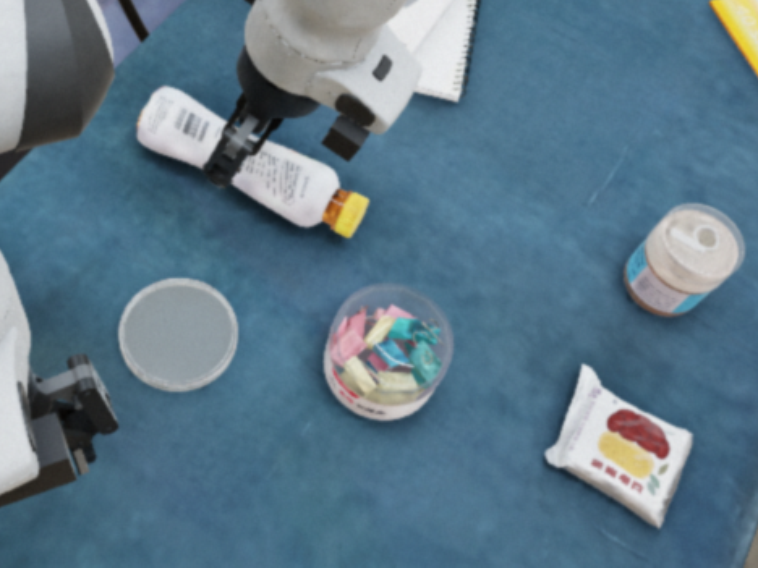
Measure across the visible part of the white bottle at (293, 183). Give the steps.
True span ≈ 5.6 cm
Edges: (278, 213), (307, 157)
Span in the image = √((307 − 278)² + (213 − 157)²) = 63 px
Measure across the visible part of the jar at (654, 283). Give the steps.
True span ≈ 6.5 cm
Edges: (628, 260), (686, 311)
Span in the image = √((686 − 628)² + (311 − 260)²) = 77 px
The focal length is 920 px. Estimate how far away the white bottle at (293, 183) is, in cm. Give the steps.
Distance = focal length × true span / span in the image = 920 × 5.6 / 63 = 81.8 cm
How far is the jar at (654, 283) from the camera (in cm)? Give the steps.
Distance = focal length × true span / span in the image = 920 × 6.5 / 77 = 77.7 cm
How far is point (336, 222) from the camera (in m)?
0.811
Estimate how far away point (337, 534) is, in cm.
71.3
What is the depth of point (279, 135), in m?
0.894
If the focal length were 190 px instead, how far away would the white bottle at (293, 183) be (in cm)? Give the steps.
Distance = focal length × true span / span in the image = 190 × 5.6 / 63 = 16.9 cm
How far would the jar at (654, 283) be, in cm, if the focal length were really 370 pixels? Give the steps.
Distance = focal length × true span / span in the image = 370 × 6.5 / 77 = 31.2 cm
